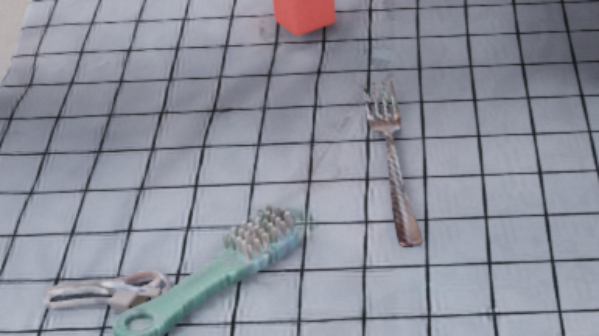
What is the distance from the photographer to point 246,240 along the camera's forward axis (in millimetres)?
877

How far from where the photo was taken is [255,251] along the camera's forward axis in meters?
0.872

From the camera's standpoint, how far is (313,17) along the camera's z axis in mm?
1118

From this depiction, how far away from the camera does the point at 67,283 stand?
2.874 ft

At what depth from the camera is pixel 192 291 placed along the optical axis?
84.9 centimetres

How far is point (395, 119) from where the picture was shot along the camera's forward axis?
39.53 inches

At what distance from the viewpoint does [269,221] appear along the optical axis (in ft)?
2.931

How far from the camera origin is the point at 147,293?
85.8cm
